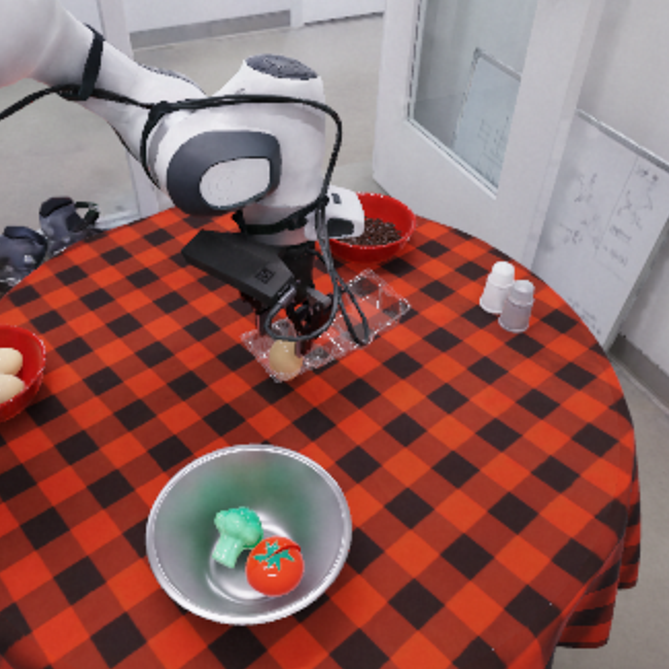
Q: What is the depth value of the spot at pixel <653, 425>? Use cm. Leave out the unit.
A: 186.2
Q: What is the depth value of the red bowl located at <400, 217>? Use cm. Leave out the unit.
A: 115.4
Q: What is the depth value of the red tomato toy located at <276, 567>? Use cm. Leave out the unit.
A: 66.0
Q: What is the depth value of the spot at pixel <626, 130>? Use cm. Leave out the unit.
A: 179.0
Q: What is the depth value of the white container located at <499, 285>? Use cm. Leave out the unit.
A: 100.1
